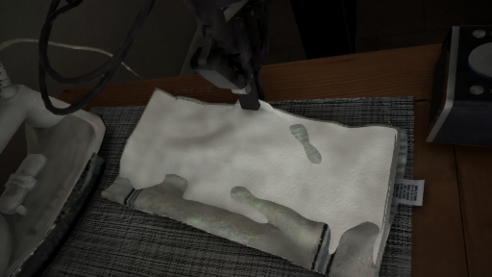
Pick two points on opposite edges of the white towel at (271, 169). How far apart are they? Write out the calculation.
Real size ~ 14.8 cm
Endpoints: (245, 245), (291, 113)
Size in the image = sqrt((291 - 245)**2 + (245 - 113)**2) = 140 px
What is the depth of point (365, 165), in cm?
37.1
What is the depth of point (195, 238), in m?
0.40
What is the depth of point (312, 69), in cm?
48.2
